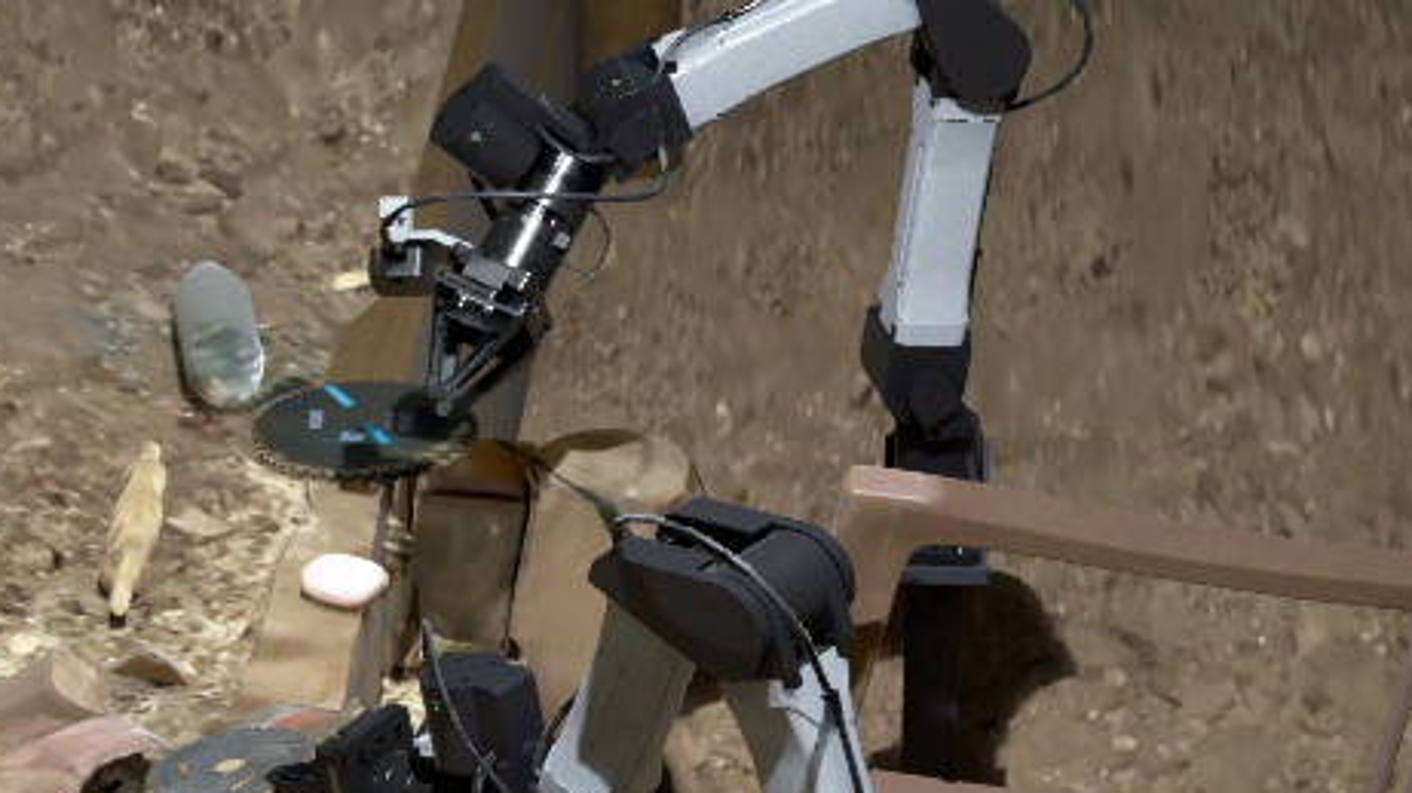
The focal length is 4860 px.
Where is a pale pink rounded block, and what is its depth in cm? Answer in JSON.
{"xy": [347, 580], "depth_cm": 354.3}
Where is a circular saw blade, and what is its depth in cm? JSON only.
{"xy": [271, 754], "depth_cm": 318.9}
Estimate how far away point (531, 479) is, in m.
3.750
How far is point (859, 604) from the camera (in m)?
3.458
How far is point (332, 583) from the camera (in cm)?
354.6
